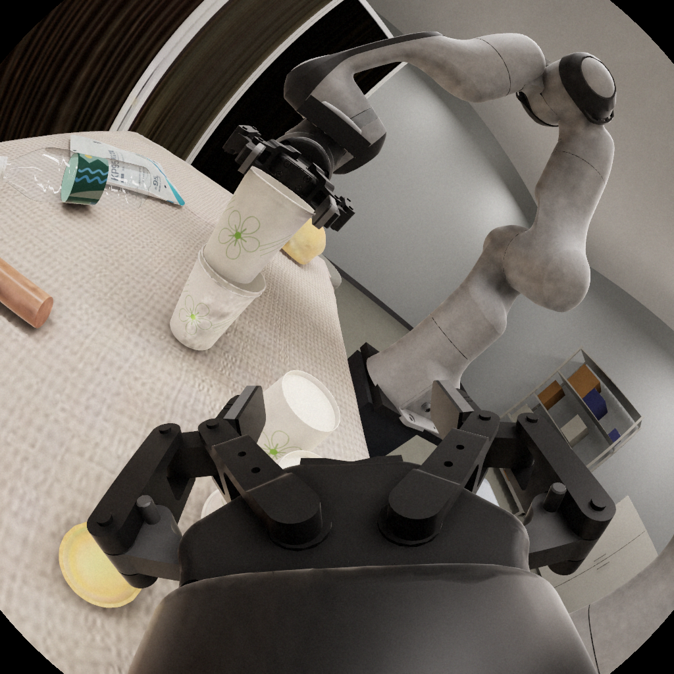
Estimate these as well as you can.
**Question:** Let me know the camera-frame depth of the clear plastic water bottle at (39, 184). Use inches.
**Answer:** 6.7 inches.

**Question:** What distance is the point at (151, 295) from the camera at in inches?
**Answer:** 10.7 inches.

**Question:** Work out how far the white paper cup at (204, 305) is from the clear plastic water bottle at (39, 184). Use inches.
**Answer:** 9.8 inches.

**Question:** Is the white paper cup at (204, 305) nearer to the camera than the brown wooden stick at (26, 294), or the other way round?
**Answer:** The brown wooden stick.

